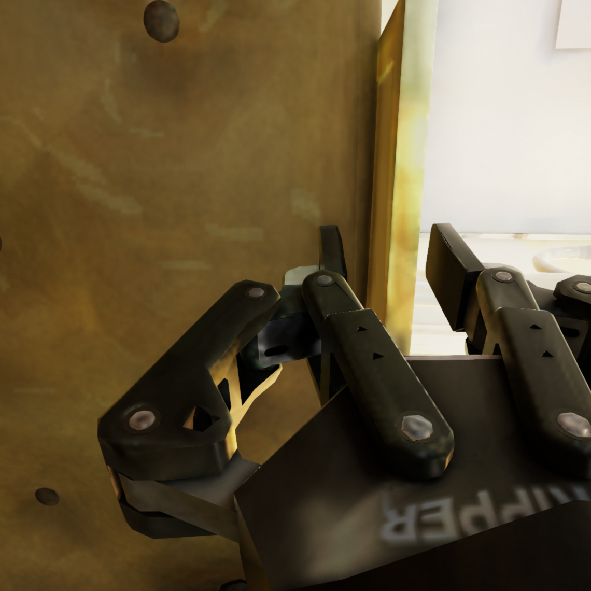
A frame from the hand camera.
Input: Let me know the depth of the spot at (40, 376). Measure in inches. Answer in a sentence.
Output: The spot at (40, 376) is at a depth of 9.1 in.
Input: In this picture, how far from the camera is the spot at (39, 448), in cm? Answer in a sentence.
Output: The camera is separated from the spot at (39, 448) by 25.0 cm.
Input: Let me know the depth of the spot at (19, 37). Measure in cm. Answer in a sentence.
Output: The spot at (19, 37) is at a depth of 17.6 cm.
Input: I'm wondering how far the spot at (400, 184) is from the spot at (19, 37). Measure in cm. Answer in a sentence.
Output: A straight line from the spot at (19, 37) to the spot at (400, 184) would be 15.7 cm long.
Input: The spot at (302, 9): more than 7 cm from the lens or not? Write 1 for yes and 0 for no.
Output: 1
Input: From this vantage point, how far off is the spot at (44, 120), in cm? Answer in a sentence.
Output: Seen from the camera, the spot at (44, 120) lies at a depth of 18.9 cm.
